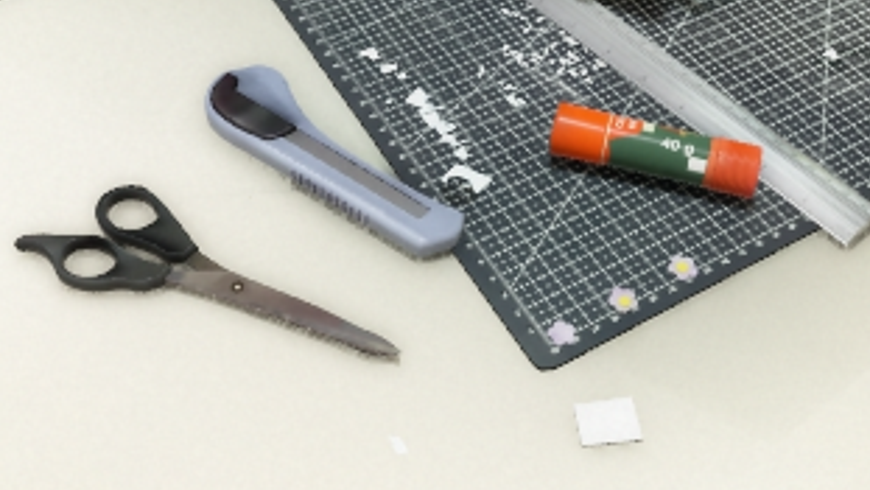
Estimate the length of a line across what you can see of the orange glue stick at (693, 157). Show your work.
True size ≈ 7.0 cm
Opposite edges: (604, 138), (757, 172)
Size in the image = √((757 − 604)² + (172 − 138)²) = 157 px
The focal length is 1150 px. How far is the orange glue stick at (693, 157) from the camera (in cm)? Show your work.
Distance from the camera = focal length × true size / size in the image = 1150 × 7.0 / 157 = 51.3 cm
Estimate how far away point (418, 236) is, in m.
0.497
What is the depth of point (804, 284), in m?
0.506
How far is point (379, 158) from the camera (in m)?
0.545
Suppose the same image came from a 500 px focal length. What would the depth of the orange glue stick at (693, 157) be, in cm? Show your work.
Distance from the camera = focal length × true size / size in the image = 500 × 7.0 / 157 = 22.3 cm
